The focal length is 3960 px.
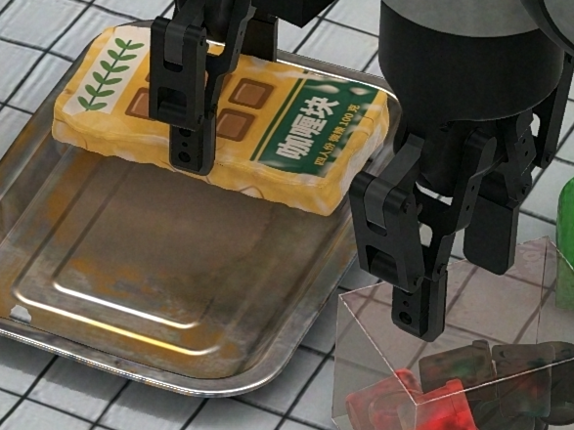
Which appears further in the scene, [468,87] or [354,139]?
[354,139]

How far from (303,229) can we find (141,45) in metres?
0.132

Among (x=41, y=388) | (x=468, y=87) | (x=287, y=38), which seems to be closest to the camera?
(x=468, y=87)

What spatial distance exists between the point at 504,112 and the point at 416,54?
43 mm

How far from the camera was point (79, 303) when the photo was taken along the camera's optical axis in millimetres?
1917

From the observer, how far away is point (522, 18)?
1539 mm

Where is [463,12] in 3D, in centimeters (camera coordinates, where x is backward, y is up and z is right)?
(-153.4, 7.9, 6.8)

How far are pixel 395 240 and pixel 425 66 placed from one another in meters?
0.074

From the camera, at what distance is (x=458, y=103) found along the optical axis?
1.571 m

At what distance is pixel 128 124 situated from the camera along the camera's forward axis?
1.967 meters

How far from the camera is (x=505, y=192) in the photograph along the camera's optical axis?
1.672 metres

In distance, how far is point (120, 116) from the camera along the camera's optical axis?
1972mm

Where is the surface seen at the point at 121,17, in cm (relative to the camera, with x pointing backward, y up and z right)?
(-209.3, 10.5, -8.7)

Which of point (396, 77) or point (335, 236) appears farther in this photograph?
point (335, 236)

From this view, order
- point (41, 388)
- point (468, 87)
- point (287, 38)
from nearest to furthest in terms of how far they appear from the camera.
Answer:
point (468, 87) → point (41, 388) → point (287, 38)

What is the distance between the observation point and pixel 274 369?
1.864 m

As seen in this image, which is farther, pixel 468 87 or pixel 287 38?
pixel 287 38

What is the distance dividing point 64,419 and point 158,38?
186mm

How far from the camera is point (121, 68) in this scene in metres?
1.996

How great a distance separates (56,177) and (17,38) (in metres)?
0.117

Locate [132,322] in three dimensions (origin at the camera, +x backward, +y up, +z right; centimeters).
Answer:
(-190.7, -5.2, -7.4)

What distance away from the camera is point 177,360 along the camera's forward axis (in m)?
1.889

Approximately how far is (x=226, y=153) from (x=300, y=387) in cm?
13.8
